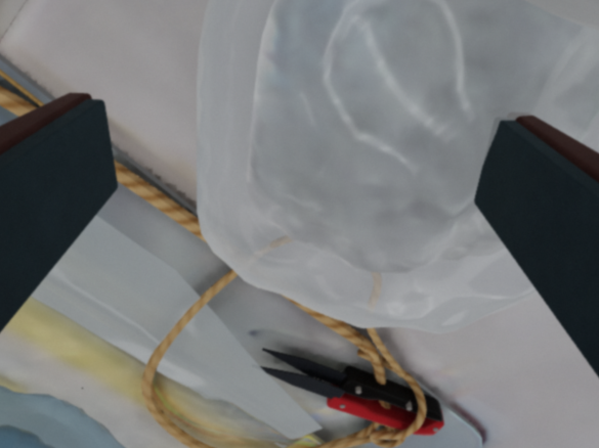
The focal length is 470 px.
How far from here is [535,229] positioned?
0.254ft

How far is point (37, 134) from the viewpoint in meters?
0.074

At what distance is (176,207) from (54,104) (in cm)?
9.4

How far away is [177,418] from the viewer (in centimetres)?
23.8

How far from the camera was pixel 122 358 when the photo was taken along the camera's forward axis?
0.215 metres

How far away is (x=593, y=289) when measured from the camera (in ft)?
0.203

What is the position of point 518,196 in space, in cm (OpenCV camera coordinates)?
(3.9, -0.5, 8.3)

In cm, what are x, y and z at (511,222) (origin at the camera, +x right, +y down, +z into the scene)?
(3.8, 0.0, 8.6)

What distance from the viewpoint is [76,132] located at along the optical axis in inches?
3.22

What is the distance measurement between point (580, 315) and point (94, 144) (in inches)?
3.37

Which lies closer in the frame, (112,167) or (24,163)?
(24,163)

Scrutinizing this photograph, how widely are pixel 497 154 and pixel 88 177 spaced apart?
0.078 metres

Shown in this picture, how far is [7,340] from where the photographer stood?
210 mm

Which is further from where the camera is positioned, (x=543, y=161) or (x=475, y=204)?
(x=475, y=204)

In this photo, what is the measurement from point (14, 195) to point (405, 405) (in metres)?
0.208

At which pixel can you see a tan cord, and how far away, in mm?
[382, 440], 247 mm

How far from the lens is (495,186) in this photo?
93 millimetres

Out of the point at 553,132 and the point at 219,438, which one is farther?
the point at 219,438
